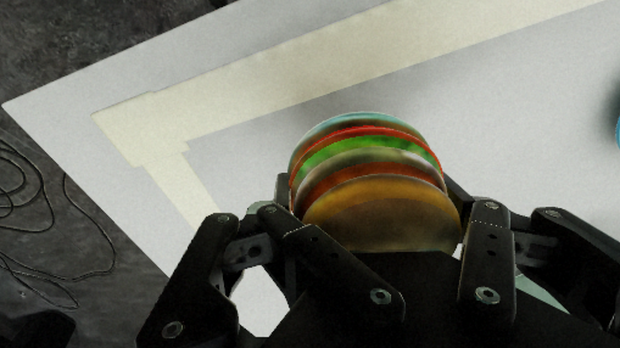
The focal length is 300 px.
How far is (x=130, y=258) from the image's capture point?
4.827ft

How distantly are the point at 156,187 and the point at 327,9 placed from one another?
17.4 cm

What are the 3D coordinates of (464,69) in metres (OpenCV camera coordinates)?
(0.090, -0.061, 0.182)

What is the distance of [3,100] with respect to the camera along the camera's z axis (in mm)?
971

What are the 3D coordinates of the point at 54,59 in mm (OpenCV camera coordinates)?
(-809, -363, 901)

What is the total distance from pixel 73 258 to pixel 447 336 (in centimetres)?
189.7

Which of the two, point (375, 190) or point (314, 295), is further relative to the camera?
point (375, 190)

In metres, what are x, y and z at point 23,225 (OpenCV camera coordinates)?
(-1.326, 0.241, 1.318)

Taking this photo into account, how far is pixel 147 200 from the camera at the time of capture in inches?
9.17

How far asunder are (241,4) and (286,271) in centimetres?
13.7

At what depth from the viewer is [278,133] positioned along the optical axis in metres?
0.20

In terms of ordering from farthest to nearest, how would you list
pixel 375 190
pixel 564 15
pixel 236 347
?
pixel 564 15, pixel 375 190, pixel 236 347

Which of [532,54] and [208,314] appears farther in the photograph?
[532,54]

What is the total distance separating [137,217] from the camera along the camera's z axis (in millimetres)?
243

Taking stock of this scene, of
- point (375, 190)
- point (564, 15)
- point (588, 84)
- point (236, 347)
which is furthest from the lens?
point (588, 84)

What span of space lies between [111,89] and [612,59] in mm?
295

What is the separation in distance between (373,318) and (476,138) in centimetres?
18.0

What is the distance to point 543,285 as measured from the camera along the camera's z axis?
117mm

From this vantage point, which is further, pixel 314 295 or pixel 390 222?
pixel 390 222

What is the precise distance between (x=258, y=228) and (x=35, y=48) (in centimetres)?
120.0

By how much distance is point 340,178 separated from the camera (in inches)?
4.76

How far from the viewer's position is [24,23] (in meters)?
0.84

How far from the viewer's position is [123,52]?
16.8cm
